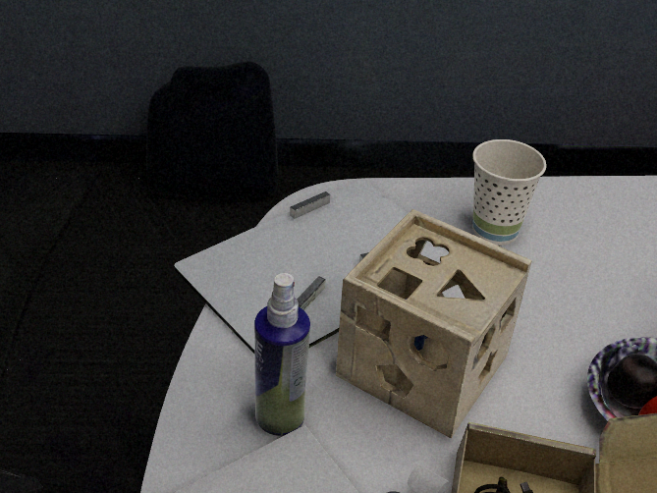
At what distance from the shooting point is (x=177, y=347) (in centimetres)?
197.4

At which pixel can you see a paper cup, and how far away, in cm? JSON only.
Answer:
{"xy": [500, 194], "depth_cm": 103.1}

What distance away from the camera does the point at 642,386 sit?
85.9 cm

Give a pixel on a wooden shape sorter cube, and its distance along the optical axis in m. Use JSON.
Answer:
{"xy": [371, 320], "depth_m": 0.917}

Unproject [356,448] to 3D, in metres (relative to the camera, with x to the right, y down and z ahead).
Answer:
(0.028, 0.199, 0.845)

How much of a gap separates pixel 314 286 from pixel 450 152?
163.0 cm

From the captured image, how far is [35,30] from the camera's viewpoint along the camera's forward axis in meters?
2.246

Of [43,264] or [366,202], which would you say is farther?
[43,264]

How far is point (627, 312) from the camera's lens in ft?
3.316

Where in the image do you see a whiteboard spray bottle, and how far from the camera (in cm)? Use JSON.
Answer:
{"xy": [283, 382], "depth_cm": 79.7}

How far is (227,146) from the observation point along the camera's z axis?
7.288 ft

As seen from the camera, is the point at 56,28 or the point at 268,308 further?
the point at 56,28

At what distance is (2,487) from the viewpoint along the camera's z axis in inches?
26.37

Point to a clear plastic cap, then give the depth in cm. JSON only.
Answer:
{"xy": [427, 483], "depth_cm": 79.0}

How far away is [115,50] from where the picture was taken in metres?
2.291

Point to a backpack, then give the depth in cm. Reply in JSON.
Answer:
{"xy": [230, 115], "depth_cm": 216.2}

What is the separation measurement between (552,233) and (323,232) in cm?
30.2

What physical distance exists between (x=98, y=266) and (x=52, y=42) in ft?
2.070

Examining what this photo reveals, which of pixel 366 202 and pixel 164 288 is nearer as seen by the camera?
pixel 366 202

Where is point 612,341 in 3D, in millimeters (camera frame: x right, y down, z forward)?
(323, 108, 974)

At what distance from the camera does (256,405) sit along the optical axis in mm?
840

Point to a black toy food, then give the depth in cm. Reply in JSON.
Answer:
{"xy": [635, 390], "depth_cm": 86.1}

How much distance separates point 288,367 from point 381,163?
5.966ft
